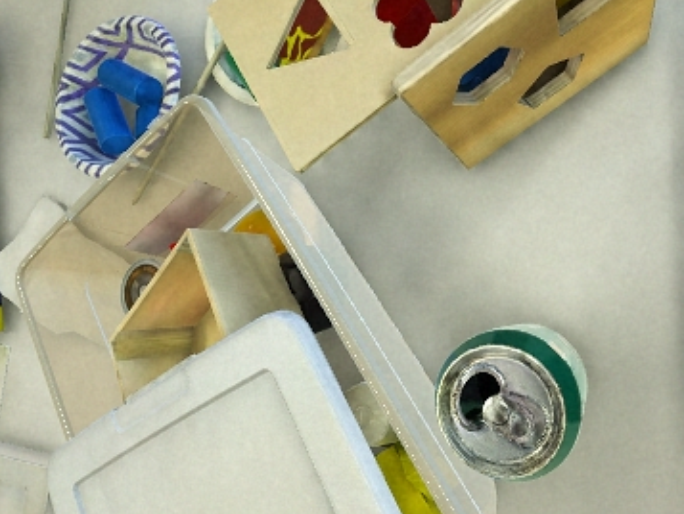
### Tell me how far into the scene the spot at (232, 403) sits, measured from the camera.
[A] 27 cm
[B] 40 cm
[A] 27 cm

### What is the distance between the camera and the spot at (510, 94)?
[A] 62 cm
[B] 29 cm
[B] 29 cm

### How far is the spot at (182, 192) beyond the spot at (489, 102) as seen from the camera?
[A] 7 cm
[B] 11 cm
[B] 11 cm

